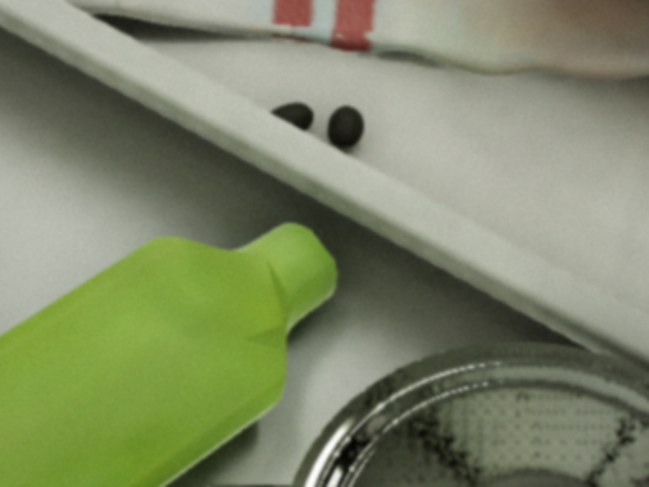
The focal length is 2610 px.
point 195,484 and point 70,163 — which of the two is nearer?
point 195,484

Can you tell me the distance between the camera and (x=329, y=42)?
609 millimetres

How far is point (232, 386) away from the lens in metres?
0.54

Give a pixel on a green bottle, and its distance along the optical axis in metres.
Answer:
(63,393), 0.517 metres

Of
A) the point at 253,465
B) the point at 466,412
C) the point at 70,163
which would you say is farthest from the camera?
the point at 70,163

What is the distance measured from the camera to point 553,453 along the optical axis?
507 millimetres

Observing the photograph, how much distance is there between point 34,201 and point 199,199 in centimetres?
3.7

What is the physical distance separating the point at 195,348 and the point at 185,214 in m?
0.06

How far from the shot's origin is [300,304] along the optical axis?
0.56m

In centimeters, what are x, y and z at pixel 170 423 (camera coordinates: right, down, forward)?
(-3.1, 3.6, 52.5)

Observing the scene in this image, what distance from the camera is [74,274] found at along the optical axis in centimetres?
57.5

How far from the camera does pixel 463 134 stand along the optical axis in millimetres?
598

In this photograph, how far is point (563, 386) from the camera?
1.708 feet

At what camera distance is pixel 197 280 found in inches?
21.42

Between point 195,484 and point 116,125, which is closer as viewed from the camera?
point 195,484

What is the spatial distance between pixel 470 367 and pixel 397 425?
0.02 meters

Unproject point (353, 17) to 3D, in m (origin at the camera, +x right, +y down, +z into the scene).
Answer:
(0.007, -0.053, 0.611)
